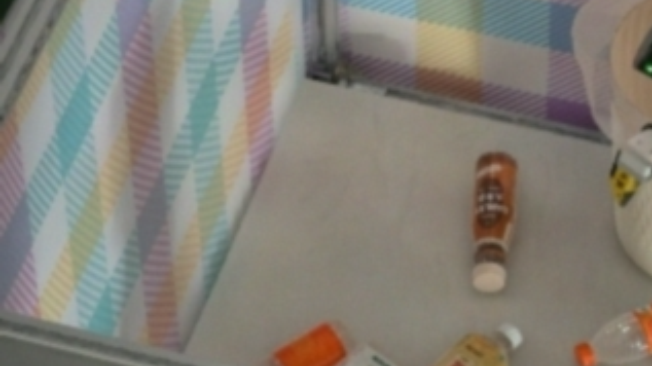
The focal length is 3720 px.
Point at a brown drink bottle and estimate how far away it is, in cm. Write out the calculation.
Location: (490, 239)
Edge pixels: (471, 210), (516, 213)
Size in the image = √((516 - 471)² + (213 - 210)²) = 45 px
Actual size ≈ 5.5 cm
Distance = focal length × actual size / size in the image = 3720 × 5.5 / 45 = 454.7 cm
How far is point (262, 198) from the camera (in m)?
4.61
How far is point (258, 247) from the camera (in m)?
4.55
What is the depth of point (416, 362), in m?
4.44
